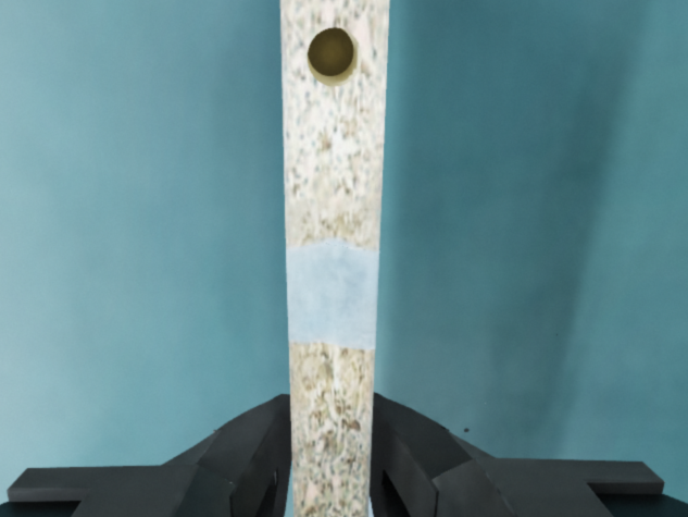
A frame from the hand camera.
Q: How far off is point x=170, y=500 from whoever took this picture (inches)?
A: 2.8
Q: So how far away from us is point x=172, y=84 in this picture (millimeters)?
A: 174
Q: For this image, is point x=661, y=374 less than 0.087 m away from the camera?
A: No
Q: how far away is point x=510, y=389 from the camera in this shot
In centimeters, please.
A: 21.0
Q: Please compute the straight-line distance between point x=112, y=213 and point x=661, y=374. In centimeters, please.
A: 18.8
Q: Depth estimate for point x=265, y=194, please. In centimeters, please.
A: 18.5
